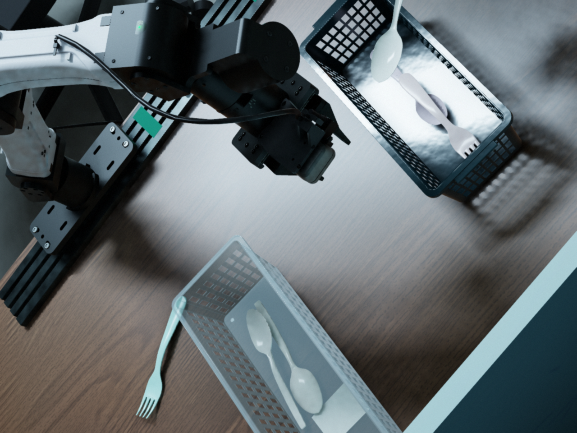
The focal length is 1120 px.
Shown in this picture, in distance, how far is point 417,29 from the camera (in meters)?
1.303

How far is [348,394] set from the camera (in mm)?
1296

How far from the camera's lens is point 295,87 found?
1.157 meters

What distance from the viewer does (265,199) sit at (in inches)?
57.03

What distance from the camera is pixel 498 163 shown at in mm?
1282

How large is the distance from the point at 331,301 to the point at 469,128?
0.867 ft

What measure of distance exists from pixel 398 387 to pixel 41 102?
1680mm

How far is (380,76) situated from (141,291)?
48.0cm

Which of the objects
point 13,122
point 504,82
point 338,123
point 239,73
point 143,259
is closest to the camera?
point 239,73

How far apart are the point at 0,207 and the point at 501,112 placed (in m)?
1.900

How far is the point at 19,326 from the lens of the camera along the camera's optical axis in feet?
5.319

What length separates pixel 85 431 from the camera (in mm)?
1496

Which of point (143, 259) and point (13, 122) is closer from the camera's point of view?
point (13, 122)

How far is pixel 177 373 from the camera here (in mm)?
1441

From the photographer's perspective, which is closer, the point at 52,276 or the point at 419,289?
the point at 419,289

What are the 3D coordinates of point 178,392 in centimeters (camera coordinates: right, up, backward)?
(-14.1, -22.5, -143.2)

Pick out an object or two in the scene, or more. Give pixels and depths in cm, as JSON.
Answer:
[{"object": "white plastic spoon", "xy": [309, 389], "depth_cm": 131.2}, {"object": "translucent plastic container", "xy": [309, 352], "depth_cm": 134.2}, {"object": "plastic fork", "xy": [409, 84], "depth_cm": 135.8}, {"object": "dark plastic container", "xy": [495, 143], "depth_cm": 120.5}]

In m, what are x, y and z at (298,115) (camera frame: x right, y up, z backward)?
(0.009, 0.096, -1.061)
